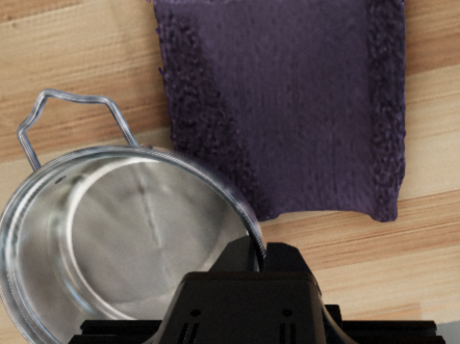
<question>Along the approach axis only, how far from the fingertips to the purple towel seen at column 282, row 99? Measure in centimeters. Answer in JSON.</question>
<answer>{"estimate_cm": 4.2}</answer>
